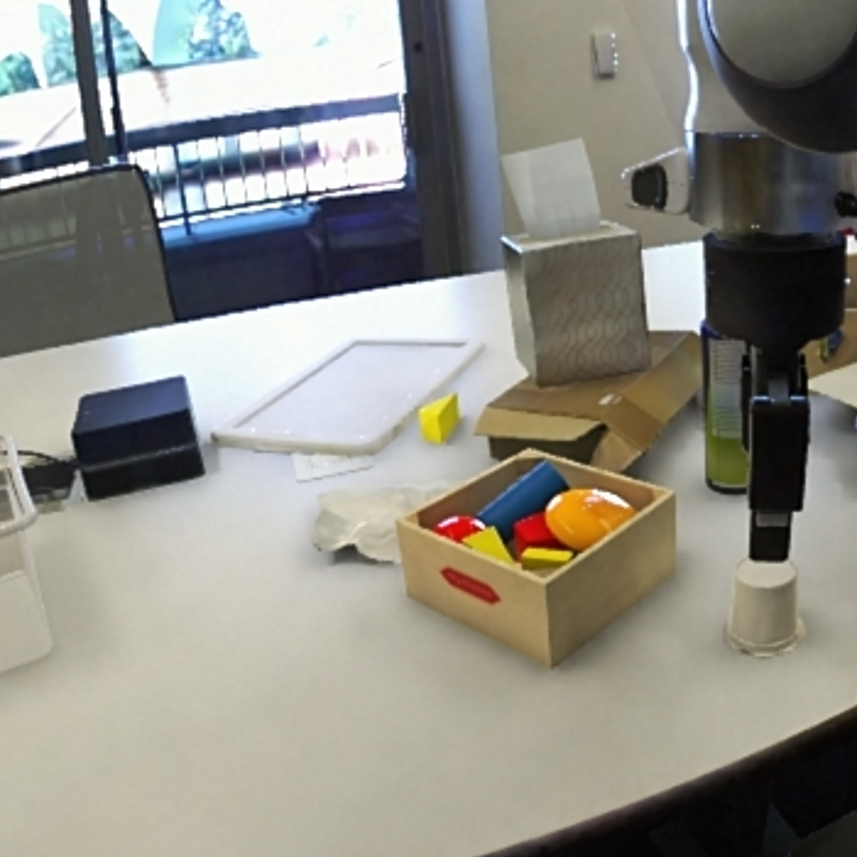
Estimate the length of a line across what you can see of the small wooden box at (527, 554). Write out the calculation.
Actual size ~ 17.1 cm
Edge pixels: (399, 517), (650, 591)
Size in pixels = sqrt((650 - 399)**2 + (591 - 517)**2) = 262 px
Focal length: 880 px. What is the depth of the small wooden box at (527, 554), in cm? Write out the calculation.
Distance = focal length * actual size / size in pixels = 880 * 17.1 / 262 = 57.4 cm
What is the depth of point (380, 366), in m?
1.052
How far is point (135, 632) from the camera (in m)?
0.562
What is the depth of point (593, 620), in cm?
51.8
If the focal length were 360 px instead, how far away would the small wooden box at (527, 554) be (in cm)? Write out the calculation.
Distance = focal length * actual size / size in pixels = 360 * 17.1 / 262 = 23.5 cm
